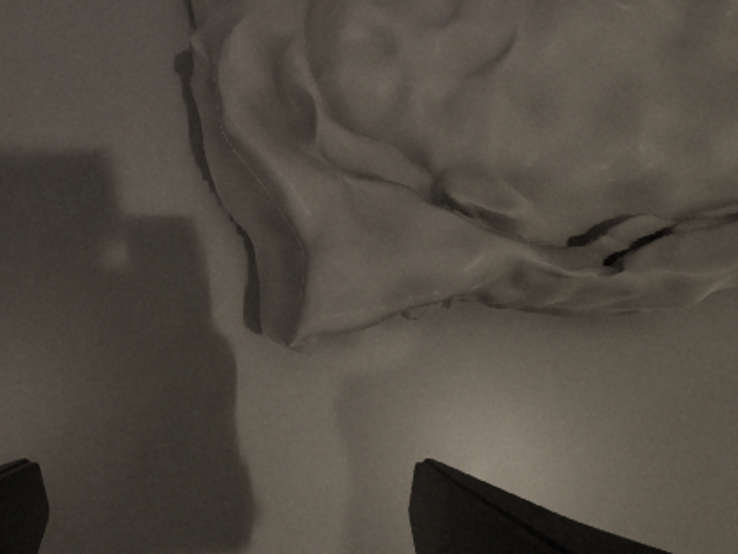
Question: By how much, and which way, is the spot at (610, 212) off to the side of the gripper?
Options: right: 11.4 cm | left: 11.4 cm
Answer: right: 11.4 cm

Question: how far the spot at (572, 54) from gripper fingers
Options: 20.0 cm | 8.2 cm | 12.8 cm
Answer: 20.0 cm

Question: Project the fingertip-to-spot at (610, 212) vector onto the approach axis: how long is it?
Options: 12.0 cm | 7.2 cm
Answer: 12.0 cm

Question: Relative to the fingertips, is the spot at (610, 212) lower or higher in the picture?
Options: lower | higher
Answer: higher

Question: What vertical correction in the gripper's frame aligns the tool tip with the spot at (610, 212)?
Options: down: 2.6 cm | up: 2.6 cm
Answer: down: 2.6 cm

